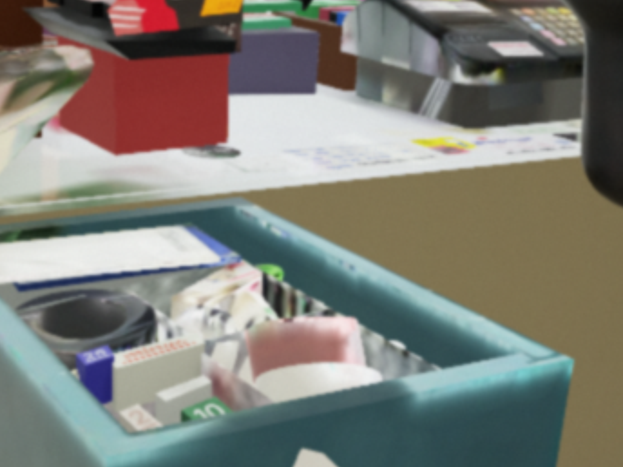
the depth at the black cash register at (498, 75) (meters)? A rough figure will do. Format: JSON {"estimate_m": 1.12}
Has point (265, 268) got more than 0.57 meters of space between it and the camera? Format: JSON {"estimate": true}
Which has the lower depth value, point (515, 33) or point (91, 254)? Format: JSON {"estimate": "point (91, 254)"}
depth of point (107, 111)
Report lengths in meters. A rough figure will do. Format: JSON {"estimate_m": 0.88}
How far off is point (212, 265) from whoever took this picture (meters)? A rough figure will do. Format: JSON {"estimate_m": 0.77}
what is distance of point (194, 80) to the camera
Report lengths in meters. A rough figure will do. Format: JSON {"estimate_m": 0.91}
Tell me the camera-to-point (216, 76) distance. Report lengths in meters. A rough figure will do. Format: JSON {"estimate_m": 0.92}
